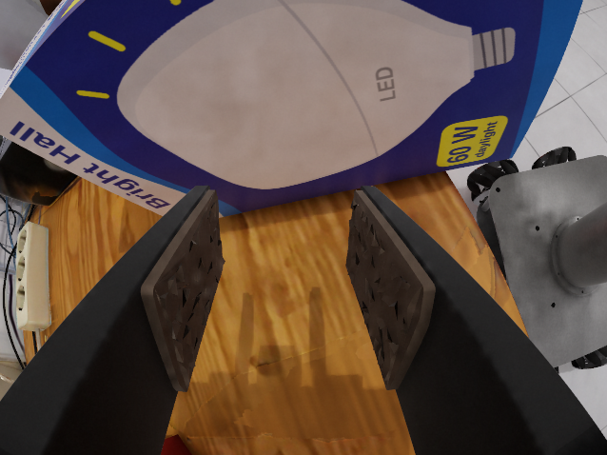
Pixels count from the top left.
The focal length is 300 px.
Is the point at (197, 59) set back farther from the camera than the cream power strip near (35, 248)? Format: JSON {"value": false}
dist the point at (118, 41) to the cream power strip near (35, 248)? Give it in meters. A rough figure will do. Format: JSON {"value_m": 0.40}
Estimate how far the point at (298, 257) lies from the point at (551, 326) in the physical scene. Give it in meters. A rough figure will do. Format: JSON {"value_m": 0.69}
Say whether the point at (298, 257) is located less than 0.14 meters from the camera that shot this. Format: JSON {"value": false}
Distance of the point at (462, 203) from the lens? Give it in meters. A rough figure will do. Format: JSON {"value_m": 0.18}
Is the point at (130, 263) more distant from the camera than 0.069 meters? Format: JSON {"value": false}
